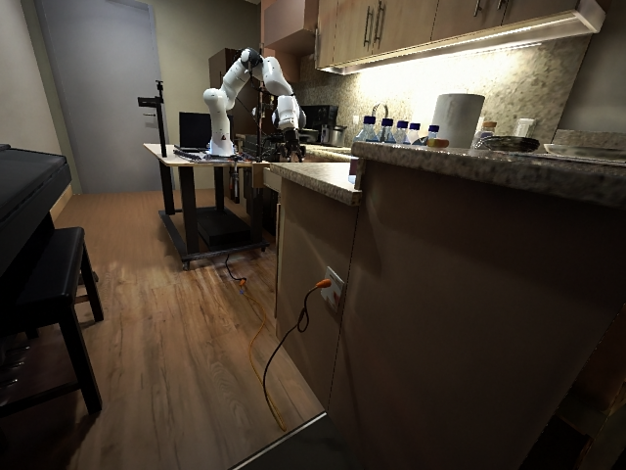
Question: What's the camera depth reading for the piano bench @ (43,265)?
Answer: Roughly 861 millimetres.

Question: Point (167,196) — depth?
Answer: Approximately 2473 millimetres.

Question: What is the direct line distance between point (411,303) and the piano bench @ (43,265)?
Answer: Straight line: 1151 millimetres.

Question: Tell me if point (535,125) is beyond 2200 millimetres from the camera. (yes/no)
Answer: no

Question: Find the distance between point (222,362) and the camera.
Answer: It's 1150 millimetres away.

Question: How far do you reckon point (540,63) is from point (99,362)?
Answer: Just about 2361 millimetres.

